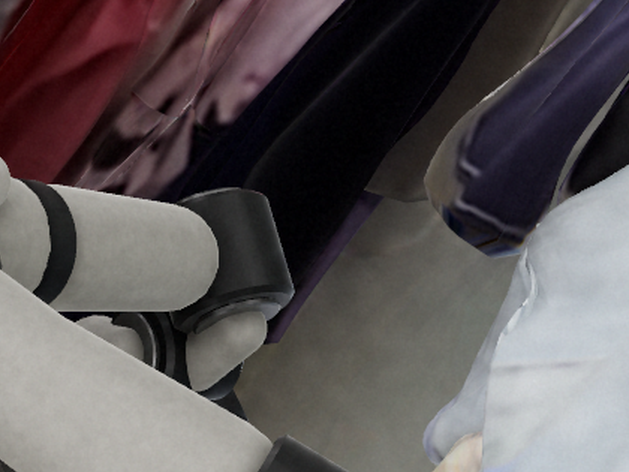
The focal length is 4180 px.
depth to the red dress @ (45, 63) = 2.6 m
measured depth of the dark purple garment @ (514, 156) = 2.4 m
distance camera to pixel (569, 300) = 2.4 m
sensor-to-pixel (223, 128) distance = 2.6 m
